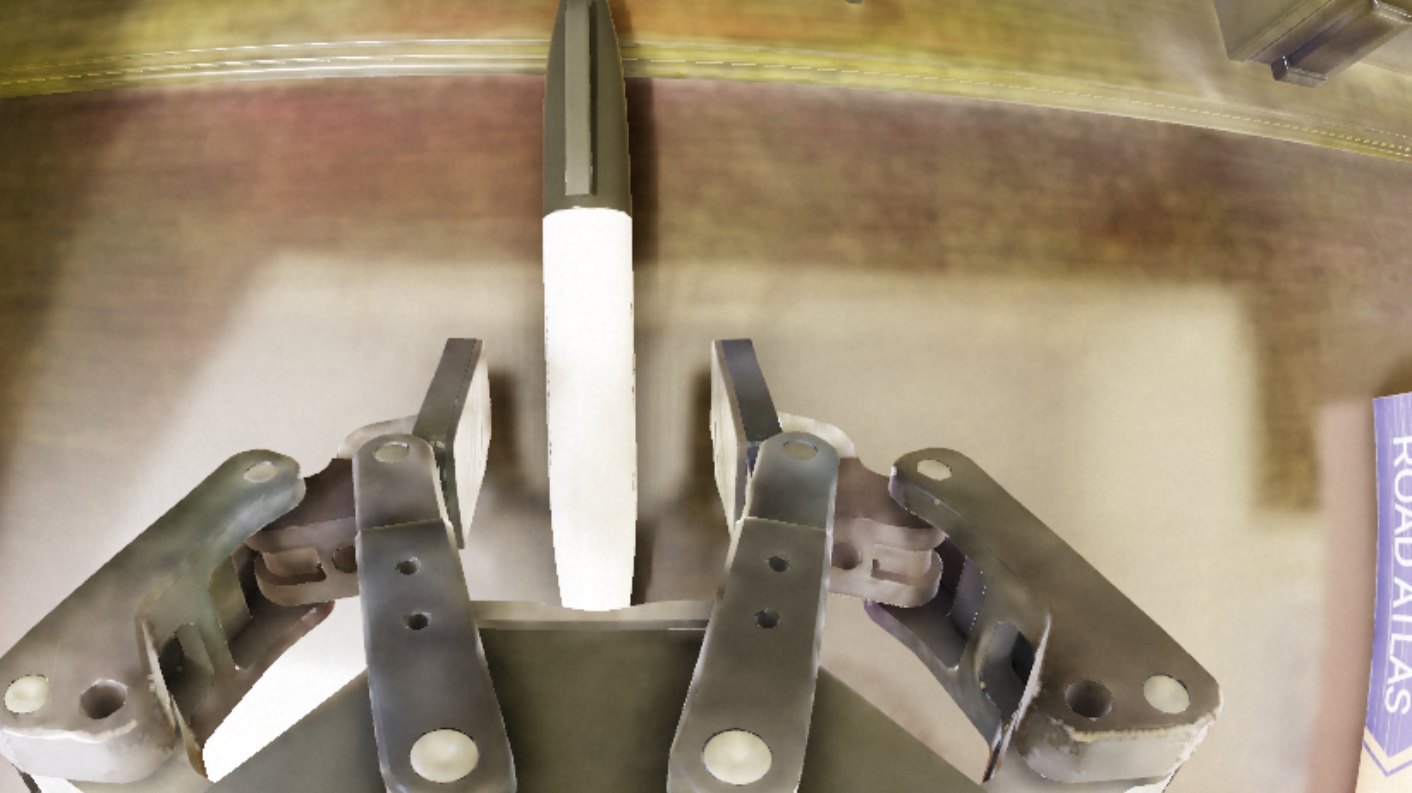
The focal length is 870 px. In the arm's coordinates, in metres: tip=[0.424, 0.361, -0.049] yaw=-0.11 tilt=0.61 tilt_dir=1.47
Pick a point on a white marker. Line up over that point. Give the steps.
White marker: at (598, 299)
Where the gripper would land: (600, 385)
Gap right in the image: about -0.001 m
Gap up in the image: about 0.015 m
Image right, in the arm's axes = (cos(yaw), sin(yaw)) = (cos(-0.11), sin(-0.11)) = (0.994, -0.110)
Image up, in the arm's axes = (-sin(yaw), cos(yaw)) = (0.110, 0.994)
Move = gap right * image right + gap up * image up = -0.001 * (0.994, -0.110) + 0.015 * (0.110, 0.994) = (0.001, 0.015) m
Target = tip + move = (0.424, 0.361) + (0.001, 0.015) = (0.425, 0.376) m
Distance to move = sqrt(0.001^2 + 0.015^2) = 0.015 m
Lined up already (within 0.02 m)? 0.015 < 0.02, so yes
